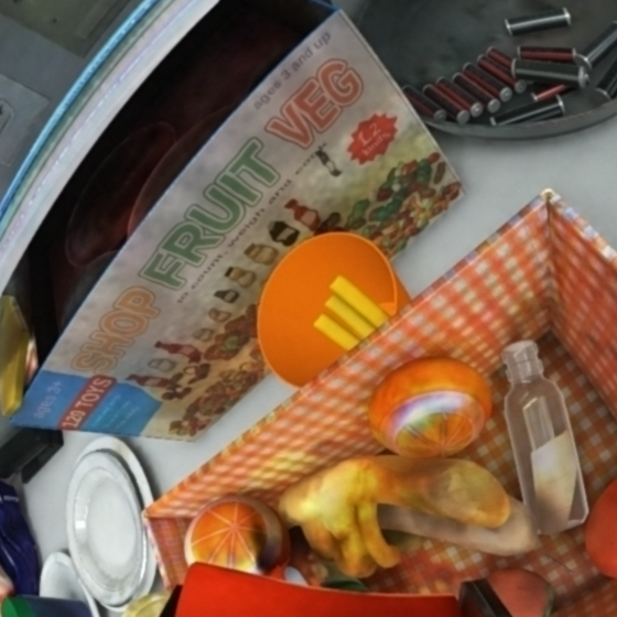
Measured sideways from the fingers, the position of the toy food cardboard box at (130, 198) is 5 in to the left.
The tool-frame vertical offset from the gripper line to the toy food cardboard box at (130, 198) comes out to 6 in up.
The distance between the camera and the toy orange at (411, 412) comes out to 7 in.
